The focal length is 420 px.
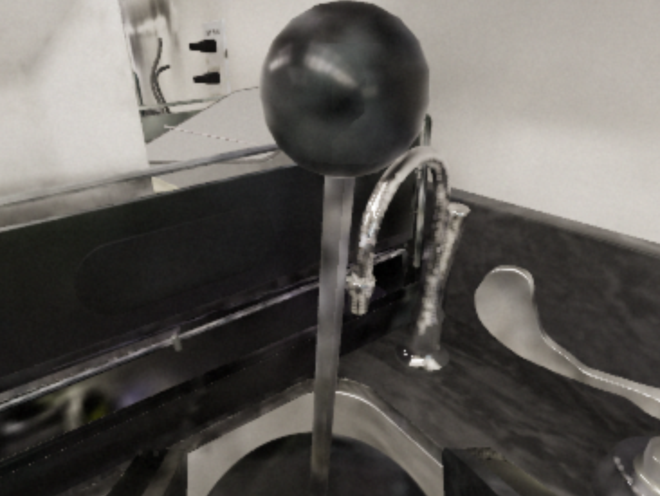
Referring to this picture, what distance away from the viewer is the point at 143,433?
0.223 m

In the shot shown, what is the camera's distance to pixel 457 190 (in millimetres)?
360

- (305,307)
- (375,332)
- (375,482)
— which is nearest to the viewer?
(375,482)

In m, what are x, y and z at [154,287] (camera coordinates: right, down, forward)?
(-0.095, 0.021, 0.208)

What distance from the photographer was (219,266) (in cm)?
23.0

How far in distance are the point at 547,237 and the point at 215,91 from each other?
0.525 metres

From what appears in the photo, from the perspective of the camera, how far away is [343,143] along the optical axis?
0.050m

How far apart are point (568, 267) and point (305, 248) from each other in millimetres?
167

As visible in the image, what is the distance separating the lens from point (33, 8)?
146 millimetres

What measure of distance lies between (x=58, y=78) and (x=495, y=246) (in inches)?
11.66

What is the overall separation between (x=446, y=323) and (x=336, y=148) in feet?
1.117

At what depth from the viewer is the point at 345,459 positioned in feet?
0.518

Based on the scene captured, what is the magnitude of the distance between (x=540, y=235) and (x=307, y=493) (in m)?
0.234

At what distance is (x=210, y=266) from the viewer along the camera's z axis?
0.226 meters

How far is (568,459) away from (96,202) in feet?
0.955

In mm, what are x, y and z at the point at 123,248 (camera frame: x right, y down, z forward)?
(-102, 0, 190)

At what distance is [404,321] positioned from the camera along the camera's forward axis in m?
0.358

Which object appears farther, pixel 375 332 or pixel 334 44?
pixel 375 332

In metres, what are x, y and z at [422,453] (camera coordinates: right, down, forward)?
(0.054, 0.128, 0.272)

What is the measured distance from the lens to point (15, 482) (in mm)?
181

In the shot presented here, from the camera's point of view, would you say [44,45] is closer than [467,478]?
No

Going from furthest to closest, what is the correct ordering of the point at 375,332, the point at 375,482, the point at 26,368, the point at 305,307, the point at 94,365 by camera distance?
the point at 305,307
the point at 375,332
the point at 94,365
the point at 26,368
the point at 375,482
